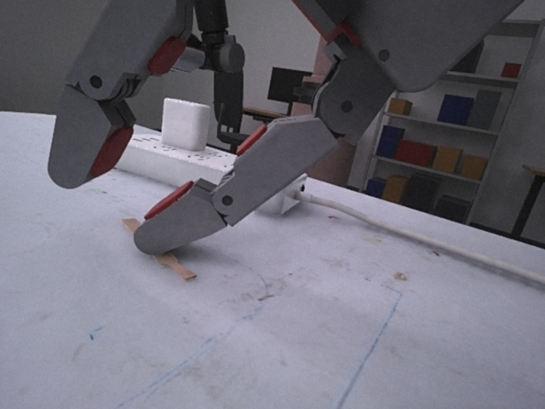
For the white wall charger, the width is 5.0 cm.
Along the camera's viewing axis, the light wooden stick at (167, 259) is 19.0 cm out.
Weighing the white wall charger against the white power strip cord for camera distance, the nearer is the white power strip cord.
